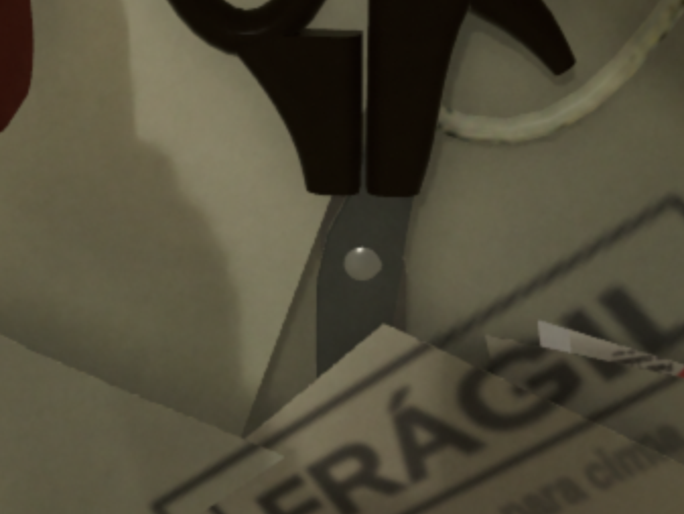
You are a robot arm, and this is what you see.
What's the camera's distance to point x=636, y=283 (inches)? 7.8 inches
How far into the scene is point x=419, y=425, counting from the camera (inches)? 7.9 inches
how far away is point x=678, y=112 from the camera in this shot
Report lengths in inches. 7.4 inches
